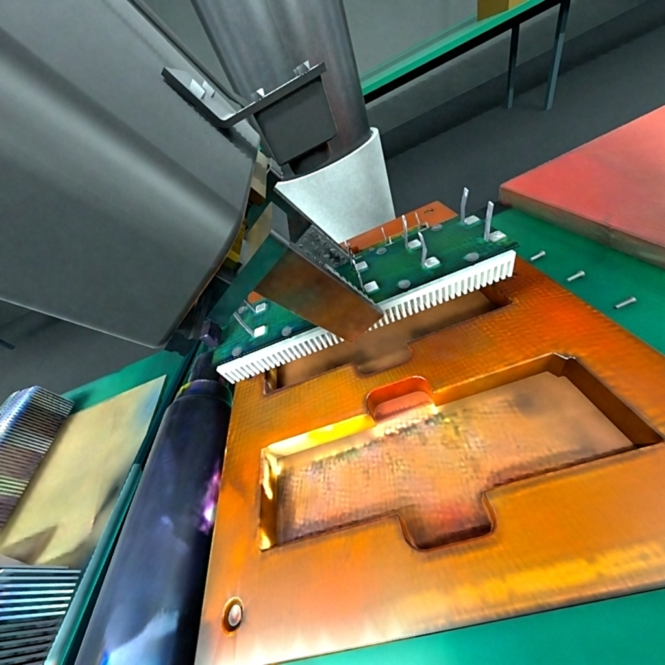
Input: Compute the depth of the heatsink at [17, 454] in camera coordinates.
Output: 26.2 cm.
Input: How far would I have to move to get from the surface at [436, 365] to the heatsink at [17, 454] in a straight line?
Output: 41.3 cm.
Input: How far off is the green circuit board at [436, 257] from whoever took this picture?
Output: 13.3 cm.
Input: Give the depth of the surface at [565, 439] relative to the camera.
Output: 11.8 cm.
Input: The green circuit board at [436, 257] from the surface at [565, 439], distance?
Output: 10.4 cm.
